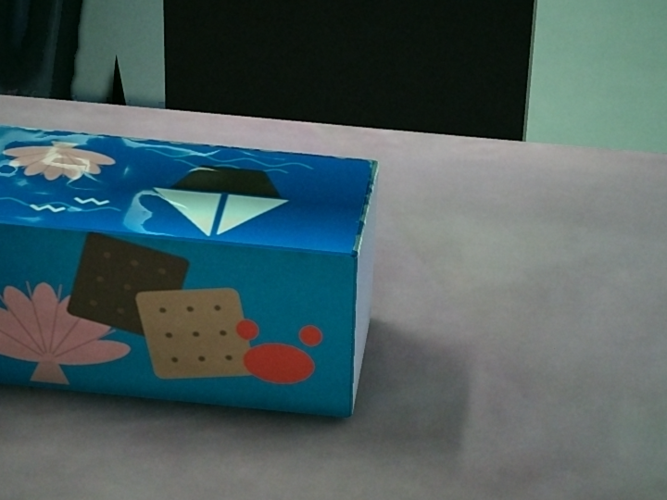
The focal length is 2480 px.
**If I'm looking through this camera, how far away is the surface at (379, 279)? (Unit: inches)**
about 27 inches

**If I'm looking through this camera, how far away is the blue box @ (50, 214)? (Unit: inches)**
about 25 inches

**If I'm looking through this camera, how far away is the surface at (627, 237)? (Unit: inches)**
about 28 inches

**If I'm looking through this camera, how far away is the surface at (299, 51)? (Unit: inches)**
about 37 inches

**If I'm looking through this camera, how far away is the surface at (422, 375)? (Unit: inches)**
about 26 inches

